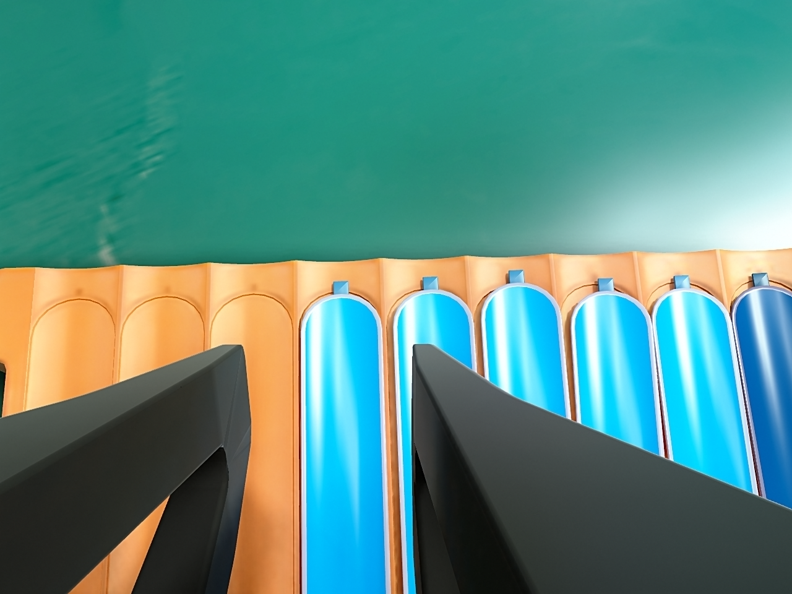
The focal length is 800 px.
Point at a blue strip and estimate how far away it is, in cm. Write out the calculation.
Position in the image: (339, 390)
Endpoints: (301, 438), (385, 437)
Apparent size = sqrt((385 - 301)^2 + (438 - 437)^2) = 84 px
Real size: about 1.4 cm
Distance from the camera = focal length * real size / apparent size = 800 * 1.4 / 84 = 13.3 cm
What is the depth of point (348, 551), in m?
0.132
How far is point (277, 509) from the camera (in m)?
0.134
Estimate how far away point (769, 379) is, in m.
0.142
